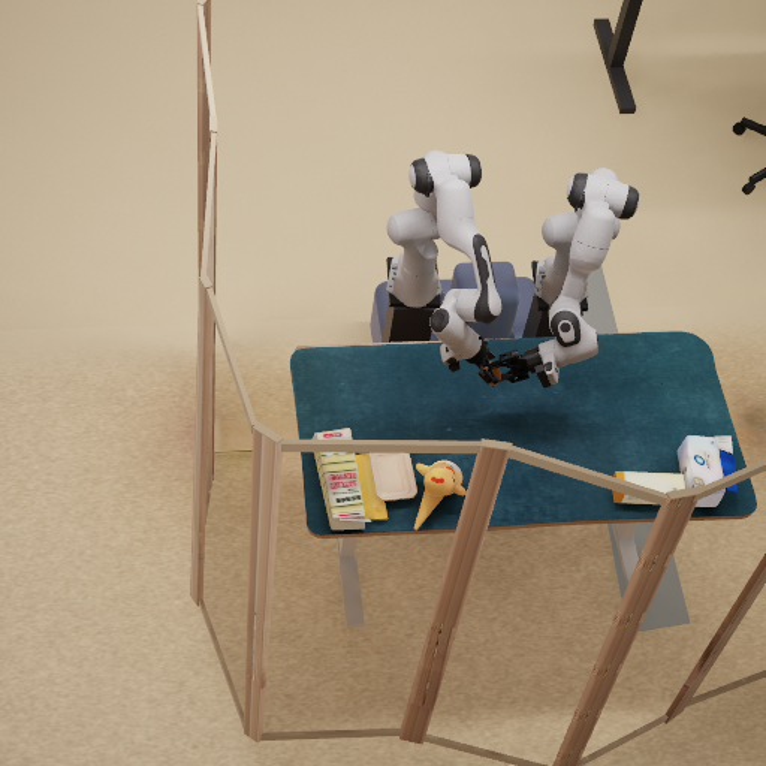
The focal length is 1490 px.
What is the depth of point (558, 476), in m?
4.63
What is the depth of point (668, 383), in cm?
488.2
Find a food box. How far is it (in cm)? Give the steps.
Position in the image: (403, 483)
Edges: (374, 479), (412, 471)
Apparent size = sqrt((412 - 374)^2 + (479 - 471)^2) = 39 px
Actual size ≈ 12.1 cm
Depth = focal length * actual size / apparent size = 1490 * 12.1 / 39 = 462.3 cm
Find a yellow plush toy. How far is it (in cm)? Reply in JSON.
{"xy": [440, 475], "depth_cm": 441.2}
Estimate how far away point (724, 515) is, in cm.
460.1
